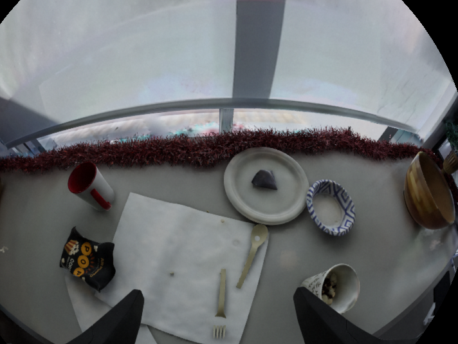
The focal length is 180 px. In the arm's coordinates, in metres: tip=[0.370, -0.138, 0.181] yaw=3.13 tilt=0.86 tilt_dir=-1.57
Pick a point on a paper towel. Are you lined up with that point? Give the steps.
Paper towel: pixel (190, 309)
Spot straight below the gripper: (215, 286)
Offset right in the image ≈ -0.051 m
Offset up in the image ≈ -0.050 m
Image right, in the arm's axes = (cos(yaw), sin(yaw)) = (cos(3.13), sin(3.13)) = (-1.000, 0.012)
Image up, in the arm's axes = (-sin(yaw), cos(yaw)) = (-0.012, -1.000)
Move = offset right × image right + offset up × image up = -0.051 × (-1.000, 0.012) + (-0.050) × (-0.012, -1.000) = (0.052, 0.049) m
Target = tip + move = (0.370, -0.138) + (0.052, 0.049) = (0.422, -0.089) m
Distance to move = √(0.052² + 0.049²) = 0.071 m
Lined up (within 0.02 m)? 0.071 ≥ 0.02, so no
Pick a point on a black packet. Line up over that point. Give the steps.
Black packet: pixel (90, 263)
Spot straight below the gripper: (215, 286)
Offset right in the image ≈ -0.271 m
Offset up in the image ≈ 0.019 m
Image right, in the arm's axes = (cos(yaw), sin(yaw)) = (cos(3.13), sin(3.13)) = (-1.000, 0.012)
Image up, in the arm's axes = (-sin(yaw), cos(yaw)) = (-0.012, -1.000)
Move = offset right × image right + offset up × image up = -0.271 × (-1.000, 0.012) + 0.019 × (-0.012, -1.000) = (0.271, -0.022) m
Target = tip + move = (0.370, -0.138) + (0.271, -0.022) = (0.641, -0.160) m
Distance to move = √(0.271² + (-0.022)²) = 0.272 m
Lined up already (within 0.02 m)? 0.272 ≥ 0.02, so no
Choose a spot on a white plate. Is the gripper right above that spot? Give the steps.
White plate: pixel (297, 183)
Spot straight below the gripper: (215, 286)
Offset right in the image ≈ 0.218 m
Offset up in the image ≈ 0.237 m
Image right, in the arm's axes = (cos(yaw), sin(yaw)) = (cos(3.13), sin(3.13)) = (-1.000, 0.012)
Image up, in the arm's axes = (-sin(yaw), cos(yaw)) = (-0.012, -1.000)
Move = offset right × image right + offset up × image up = 0.218 × (-1.000, 0.012) + 0.237 × (-0.012, -1.000) = (-0.221, -0.234) m
Target = tip + move = (0.370, -0.138) + (-0.221, -0.234) = (0.149, -0.372) m
Distance to move = √((-0.221)² + (-0.234)²) = 0.322 m
Lined up (within 0.02 m)? 0.322 ≥ 0.02, so no
